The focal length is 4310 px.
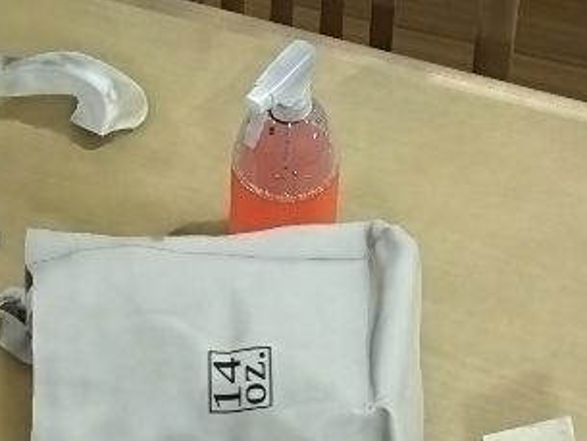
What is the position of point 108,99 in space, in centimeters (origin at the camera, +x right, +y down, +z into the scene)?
(-15.0, -9.8, 350.5)

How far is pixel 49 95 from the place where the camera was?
3.565 metres

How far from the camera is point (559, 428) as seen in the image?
3240mm

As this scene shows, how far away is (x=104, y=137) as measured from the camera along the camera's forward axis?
11.620 feet

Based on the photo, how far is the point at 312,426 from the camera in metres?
3.218

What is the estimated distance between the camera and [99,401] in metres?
3.271

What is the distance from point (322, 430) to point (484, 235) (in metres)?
0.342

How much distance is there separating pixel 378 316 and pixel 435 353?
157mm

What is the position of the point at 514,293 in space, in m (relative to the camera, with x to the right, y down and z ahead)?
(0.178, 0.059, 3.464)

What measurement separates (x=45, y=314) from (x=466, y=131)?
17.51 inches

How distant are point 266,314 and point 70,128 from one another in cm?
33.5

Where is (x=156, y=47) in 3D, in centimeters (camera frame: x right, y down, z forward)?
(-11.4, -14.4, 359.7)

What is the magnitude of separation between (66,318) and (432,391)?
12.22 inches

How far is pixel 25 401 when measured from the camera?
339.2 cm

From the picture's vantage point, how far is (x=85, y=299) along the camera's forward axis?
3313 millimetres

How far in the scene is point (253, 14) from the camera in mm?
4574

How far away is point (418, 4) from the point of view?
15.053 ft
